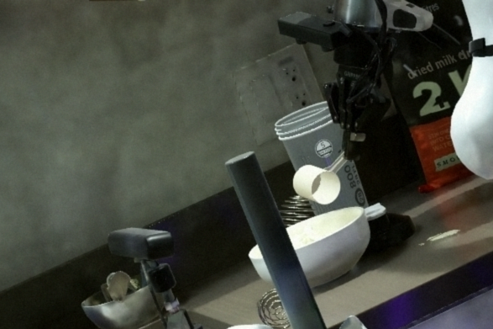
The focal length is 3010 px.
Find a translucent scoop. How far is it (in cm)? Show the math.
Location: (309, 176)
Edge pixels: (318, 167), (330, 202)
Span in pixels = √((330 − 318)² + (202 − 167)²) = 37 px
True span ≈ 5.0 cm
Depth = focal length × true span / span in pixels = 3010 × 5.0 / 37 = 406.8 cm
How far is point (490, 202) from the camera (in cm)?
407.9
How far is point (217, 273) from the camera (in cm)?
435.1
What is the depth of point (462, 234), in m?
3.96
